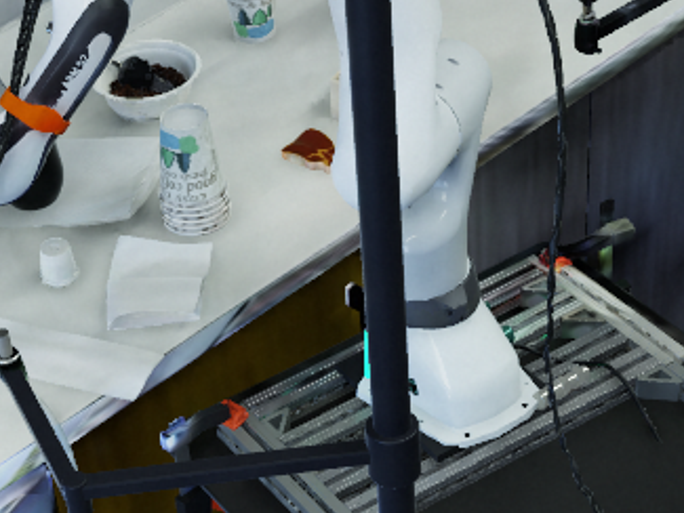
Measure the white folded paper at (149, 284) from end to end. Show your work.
True size ≈ 12.4 cm
Opposite edges: (107, 281), (203, 289)
Size in pixels = √((203 − 107)² + (289 − 281)²) = 96 px
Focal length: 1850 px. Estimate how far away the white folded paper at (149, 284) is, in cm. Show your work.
Depth = focal length × true size ÷ size in pixels = 1850 × 12.4 ÷ 96 = 239.0 cm
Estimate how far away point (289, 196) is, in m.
2.393
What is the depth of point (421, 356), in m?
2.080
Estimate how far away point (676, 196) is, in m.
2.851
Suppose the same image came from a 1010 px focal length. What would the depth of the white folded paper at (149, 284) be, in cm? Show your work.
Depth = focal length × true size ÷ size in pixels = 1010 × 12.4 ÷ 96 = 130.5 cm
